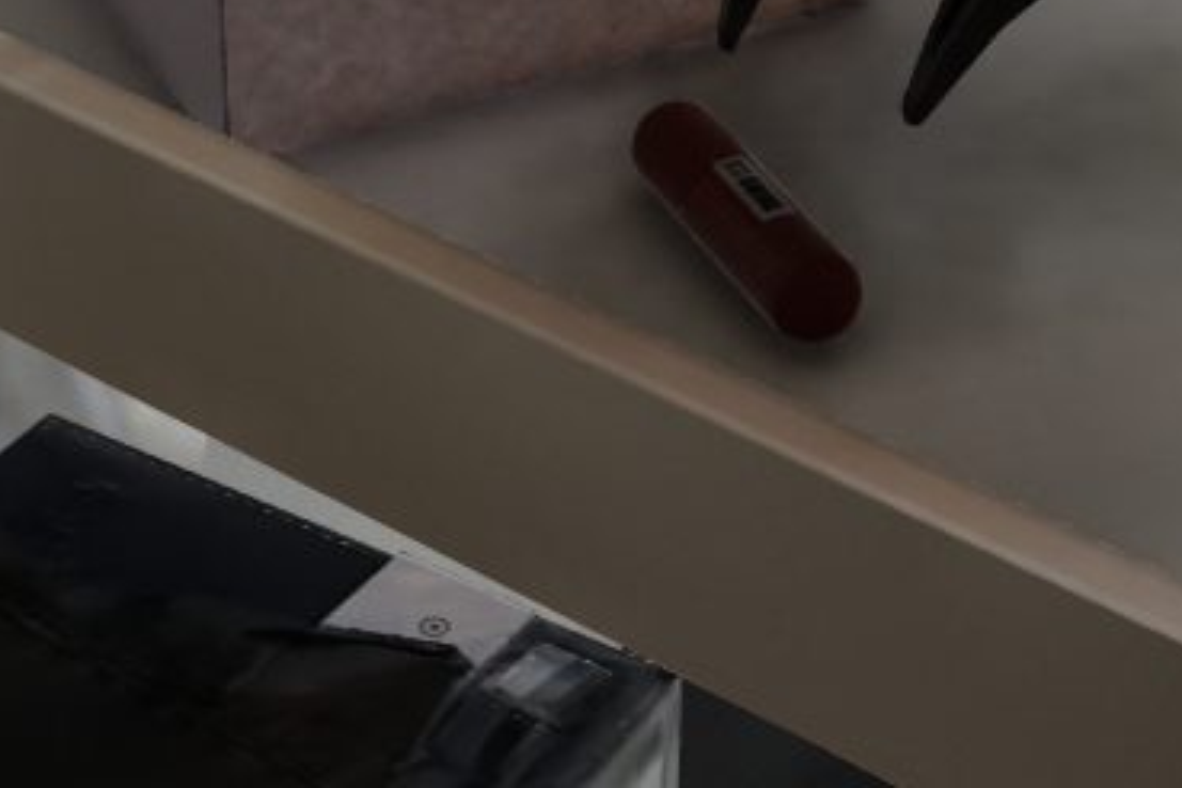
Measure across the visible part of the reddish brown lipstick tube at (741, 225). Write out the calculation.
Physical size ≈ 2.2 cm
Endpoints: (708, 255), (782, 189)
Apparent size = √((782 - 708)² + (255 - 189)²) = 99 px
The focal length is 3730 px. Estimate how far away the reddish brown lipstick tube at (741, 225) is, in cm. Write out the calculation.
Depth = focal length × physical size / apparent size = 3730 × 2.2 / 99 = 82.9 cm
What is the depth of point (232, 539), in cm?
135.1
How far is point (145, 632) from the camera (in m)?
1.305
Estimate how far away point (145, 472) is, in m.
1.379
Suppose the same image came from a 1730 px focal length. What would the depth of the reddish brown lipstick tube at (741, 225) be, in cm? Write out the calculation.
Depth = focal length × physical size / apparent size = 1730 × 2.2 / 99 = 38.4 cm
